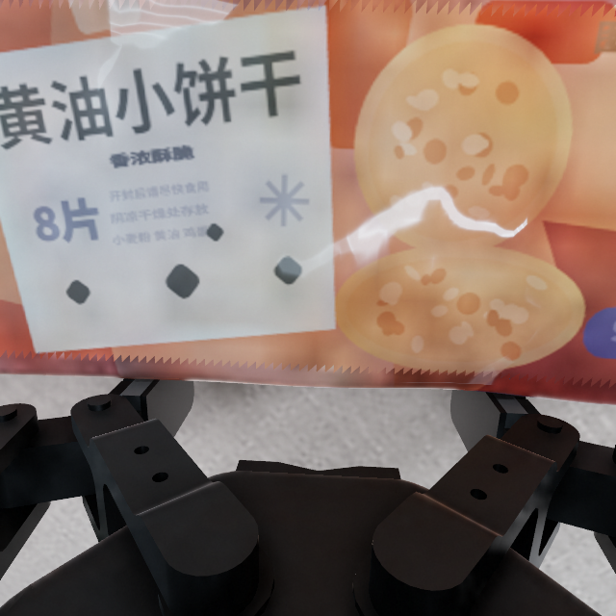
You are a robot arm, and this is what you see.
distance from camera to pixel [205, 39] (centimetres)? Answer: Approximately 9.3 centimetres.
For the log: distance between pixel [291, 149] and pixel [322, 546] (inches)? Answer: Approximately 3.0 inches.
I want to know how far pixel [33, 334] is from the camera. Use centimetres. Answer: Approximately 11.4 centimetres.
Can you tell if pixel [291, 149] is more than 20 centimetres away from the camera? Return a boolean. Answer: False
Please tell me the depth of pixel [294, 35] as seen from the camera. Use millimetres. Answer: Approximately 91 millimetres.
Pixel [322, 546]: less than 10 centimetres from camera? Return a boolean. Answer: True
